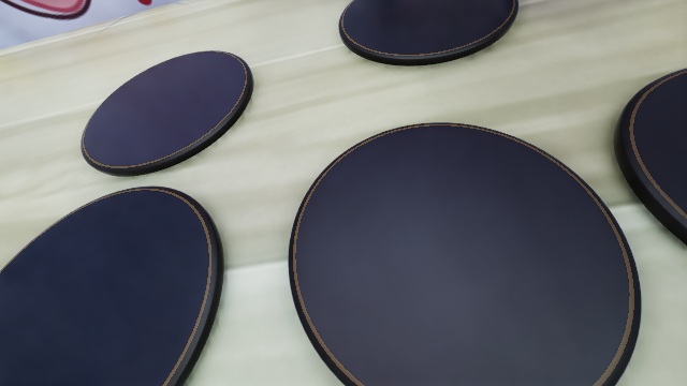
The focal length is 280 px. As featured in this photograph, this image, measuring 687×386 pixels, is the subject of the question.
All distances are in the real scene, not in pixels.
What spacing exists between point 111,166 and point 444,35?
199 millimetres

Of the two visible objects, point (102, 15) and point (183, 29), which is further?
point (102, 15)

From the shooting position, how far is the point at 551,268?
0.273ft

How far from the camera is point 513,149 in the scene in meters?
0.108

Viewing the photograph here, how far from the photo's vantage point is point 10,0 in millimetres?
280

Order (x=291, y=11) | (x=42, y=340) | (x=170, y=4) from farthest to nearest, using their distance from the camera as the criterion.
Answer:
(x=170, y=4) > (x=291, y=11) > (x=42, y=340)

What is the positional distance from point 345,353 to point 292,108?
0.125m

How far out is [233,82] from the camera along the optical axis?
173mm

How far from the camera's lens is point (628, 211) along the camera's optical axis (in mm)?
95

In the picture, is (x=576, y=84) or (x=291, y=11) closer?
(x=576, y=84)

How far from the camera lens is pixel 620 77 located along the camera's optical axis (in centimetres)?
12.7

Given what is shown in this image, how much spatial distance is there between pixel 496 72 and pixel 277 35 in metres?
0.154

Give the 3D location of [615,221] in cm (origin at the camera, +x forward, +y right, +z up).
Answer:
(8.8, 8.6, -0.9)

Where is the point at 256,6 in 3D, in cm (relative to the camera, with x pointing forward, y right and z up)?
(24.3, -7.7, 16.4)

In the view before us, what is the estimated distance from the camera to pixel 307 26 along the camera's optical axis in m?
0.207

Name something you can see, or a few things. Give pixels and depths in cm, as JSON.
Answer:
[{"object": "dark round coaster", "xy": [157, 116], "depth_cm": 16.7}]

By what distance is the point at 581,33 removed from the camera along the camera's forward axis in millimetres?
148
